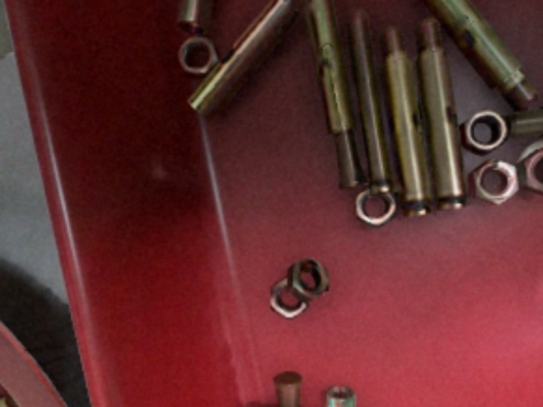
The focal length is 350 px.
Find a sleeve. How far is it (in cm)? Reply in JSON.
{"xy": [256, 36], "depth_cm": 10.2}
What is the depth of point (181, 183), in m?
0.10
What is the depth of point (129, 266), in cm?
8.4
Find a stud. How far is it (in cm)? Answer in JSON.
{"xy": [377, 148], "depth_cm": 10.2}
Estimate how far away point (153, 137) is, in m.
0.10
